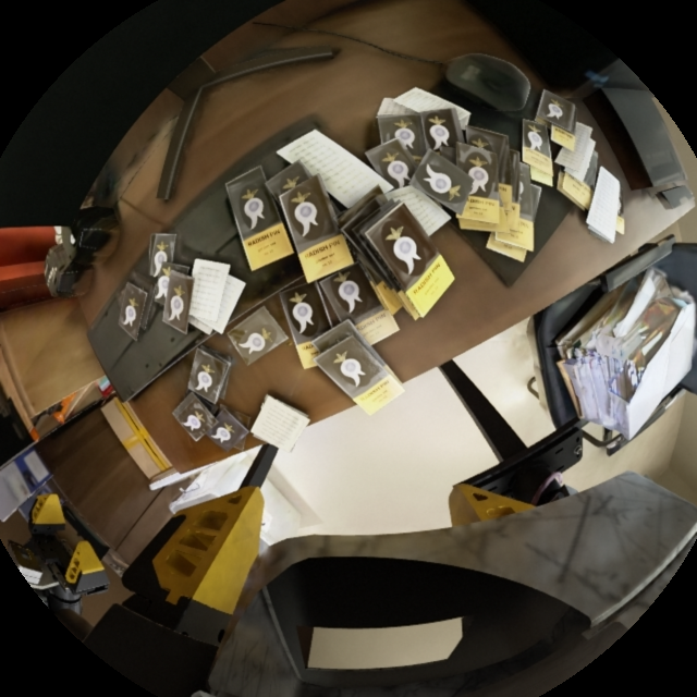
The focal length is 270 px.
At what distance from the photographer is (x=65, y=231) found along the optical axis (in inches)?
7.51

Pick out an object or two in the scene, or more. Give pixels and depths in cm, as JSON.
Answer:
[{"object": "clear plastic packet", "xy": [252, 338], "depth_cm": 27.5}, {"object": "dark grey flat panel", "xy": [119, 363], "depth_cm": 28.4}, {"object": "small clear packet", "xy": [202, 370], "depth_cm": 28.3}]

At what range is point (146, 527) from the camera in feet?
2.488

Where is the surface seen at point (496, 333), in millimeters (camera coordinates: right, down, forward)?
(157, -16, 262)

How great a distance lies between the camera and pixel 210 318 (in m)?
0.246

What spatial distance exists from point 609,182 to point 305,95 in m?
0.373

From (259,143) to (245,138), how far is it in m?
0.020

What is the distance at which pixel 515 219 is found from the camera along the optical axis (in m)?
0.212

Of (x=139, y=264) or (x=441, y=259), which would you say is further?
(x=139, y=264)

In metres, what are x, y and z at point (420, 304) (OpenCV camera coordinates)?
(0.062, -0.038, 0.226)

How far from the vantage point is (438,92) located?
0.191 metres

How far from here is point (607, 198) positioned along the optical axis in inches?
7.33

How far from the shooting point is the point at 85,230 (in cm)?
19.4

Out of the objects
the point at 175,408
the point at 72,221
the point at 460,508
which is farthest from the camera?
the point at 175,408

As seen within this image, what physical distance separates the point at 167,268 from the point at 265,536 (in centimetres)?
109.8

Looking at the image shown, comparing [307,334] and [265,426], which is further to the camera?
[265,426]

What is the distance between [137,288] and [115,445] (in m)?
1.087

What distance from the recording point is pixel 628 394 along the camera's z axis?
0.326 meters
